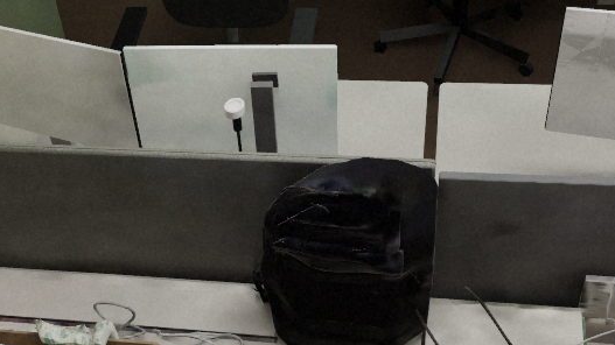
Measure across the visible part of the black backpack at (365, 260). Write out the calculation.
True size ≈ 38.4 cm
Edges: (262, 247), (434, 270)
Size in the image = √((434 − 262)² + (270 − 247)²) = 174 px
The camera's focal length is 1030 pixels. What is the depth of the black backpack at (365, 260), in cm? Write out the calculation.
Distance from the camera = focal length × true size ÷ size in the image = 1030 × 38.4 ÷ 174 = 227.3 cm
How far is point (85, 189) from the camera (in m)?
2.465
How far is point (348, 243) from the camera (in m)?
2.131
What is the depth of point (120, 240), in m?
2.579
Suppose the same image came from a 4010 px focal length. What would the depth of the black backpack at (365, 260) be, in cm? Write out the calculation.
Distance from the camera = focal length × true size ÷ size in the image = 4010 × 38.4 ÷ 174 = 885.0 cm
